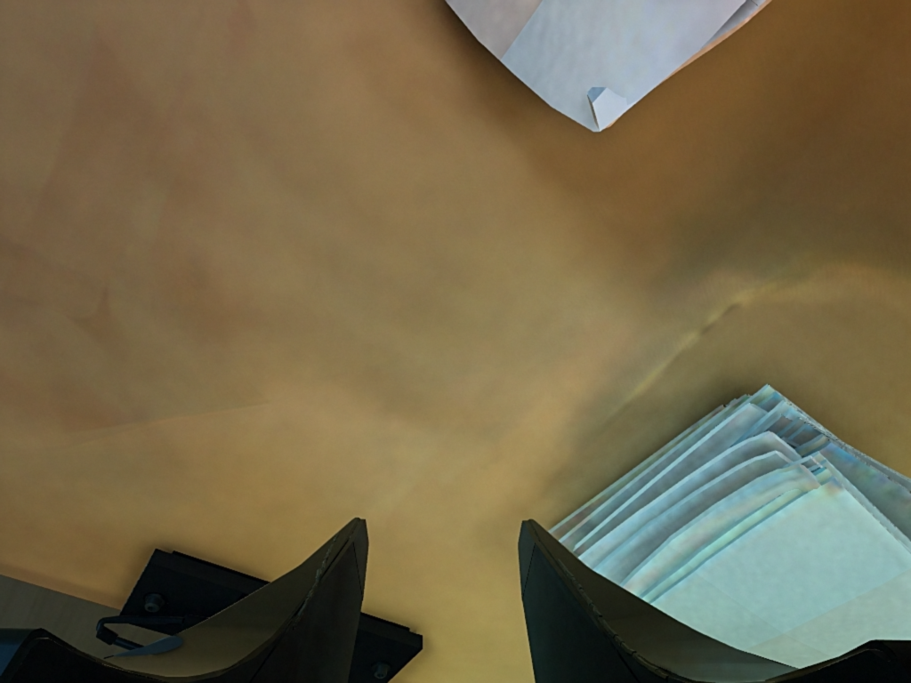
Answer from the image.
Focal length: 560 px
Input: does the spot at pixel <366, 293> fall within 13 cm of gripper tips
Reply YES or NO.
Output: NO
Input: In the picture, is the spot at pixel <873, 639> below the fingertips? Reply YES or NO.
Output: YES
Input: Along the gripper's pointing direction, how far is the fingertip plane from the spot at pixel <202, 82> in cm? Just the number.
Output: 17
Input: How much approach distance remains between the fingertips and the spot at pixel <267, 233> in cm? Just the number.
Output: 16
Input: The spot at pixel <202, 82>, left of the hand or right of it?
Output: left
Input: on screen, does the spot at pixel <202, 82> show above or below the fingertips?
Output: above
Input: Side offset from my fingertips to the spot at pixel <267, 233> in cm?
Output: 9 to the left
